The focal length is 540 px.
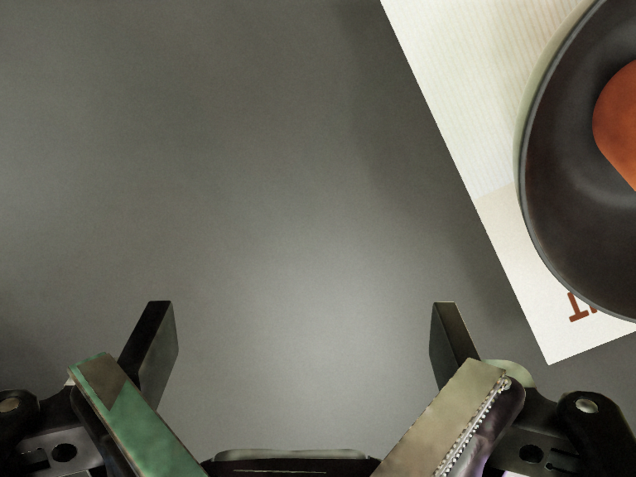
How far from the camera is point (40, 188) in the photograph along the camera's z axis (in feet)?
1.11

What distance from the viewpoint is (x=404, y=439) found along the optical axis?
0.11 metres

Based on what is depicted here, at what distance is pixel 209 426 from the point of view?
0.42 m

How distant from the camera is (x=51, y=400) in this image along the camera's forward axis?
0.14 meters

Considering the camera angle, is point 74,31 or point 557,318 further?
point 557,318

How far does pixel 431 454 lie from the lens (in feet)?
0.34

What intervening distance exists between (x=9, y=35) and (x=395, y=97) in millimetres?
217

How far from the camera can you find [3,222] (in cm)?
34.8

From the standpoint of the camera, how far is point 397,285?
367mm

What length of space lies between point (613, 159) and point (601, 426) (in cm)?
16.1

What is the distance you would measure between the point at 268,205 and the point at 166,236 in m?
0.07

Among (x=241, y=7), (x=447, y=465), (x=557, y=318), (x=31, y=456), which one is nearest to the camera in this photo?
(x=447, y=465)

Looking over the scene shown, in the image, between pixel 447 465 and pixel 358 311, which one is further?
pixel 358 311

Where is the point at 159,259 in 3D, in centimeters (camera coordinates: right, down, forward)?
(-10.5, 1.4, 35.9)

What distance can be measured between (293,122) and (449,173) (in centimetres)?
9.9

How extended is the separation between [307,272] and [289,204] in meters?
0.05

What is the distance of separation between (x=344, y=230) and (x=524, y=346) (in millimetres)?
159

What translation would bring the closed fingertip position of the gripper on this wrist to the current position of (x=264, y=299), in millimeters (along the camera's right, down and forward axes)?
(-32, 19, 182)

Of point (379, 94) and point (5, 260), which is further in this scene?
point (5, 260)

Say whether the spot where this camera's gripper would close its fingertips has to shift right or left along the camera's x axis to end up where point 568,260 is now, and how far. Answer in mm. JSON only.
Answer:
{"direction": "right", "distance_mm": 126}

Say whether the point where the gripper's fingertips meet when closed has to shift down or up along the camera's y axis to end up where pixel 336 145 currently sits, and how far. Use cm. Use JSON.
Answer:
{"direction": "up", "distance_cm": 7.9}

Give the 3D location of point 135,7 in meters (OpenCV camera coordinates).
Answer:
(-0.098, -0.124, 0.292)

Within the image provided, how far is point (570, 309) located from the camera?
0.32m

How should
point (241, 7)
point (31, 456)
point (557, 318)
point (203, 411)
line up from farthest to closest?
point (203, 411)
point (557, 318)
point (241, 7)
point (31, 456)

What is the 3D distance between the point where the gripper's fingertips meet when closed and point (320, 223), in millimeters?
161

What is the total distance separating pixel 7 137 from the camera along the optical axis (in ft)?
1.06

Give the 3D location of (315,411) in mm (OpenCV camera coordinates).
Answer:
(-2, 132, 415)
